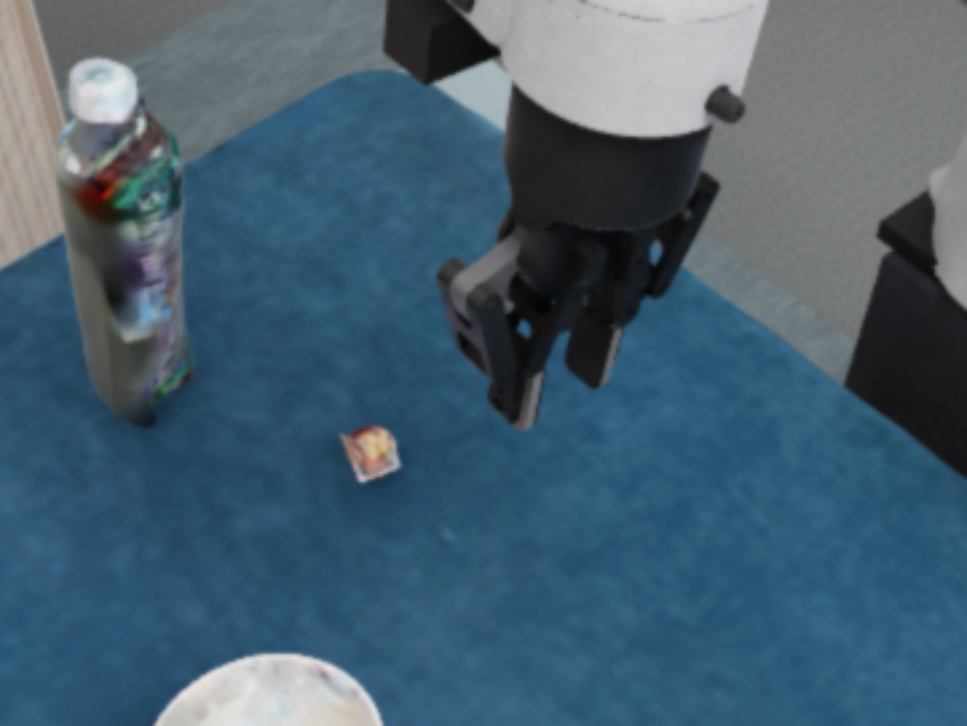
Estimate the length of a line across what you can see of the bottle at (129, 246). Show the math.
Actual size ≈ 6.1 cm
Edge pixels: (67, 254), (181, 240)
Size in pixels = √((181 − 67)² + (254 − 240)²) = 115 px
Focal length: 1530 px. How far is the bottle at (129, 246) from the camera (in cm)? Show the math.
Distance = focal length × actual size / size in pixels = 1530 × 6.1 / 115 = 81.2 cm
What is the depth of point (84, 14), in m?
2.32
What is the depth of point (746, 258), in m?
2.04
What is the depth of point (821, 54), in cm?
229.6
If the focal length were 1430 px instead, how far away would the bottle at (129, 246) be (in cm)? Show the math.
Distance = focal length × actual size / size in pixels = 1430 × 6.1 / 115 = 75.9 cm
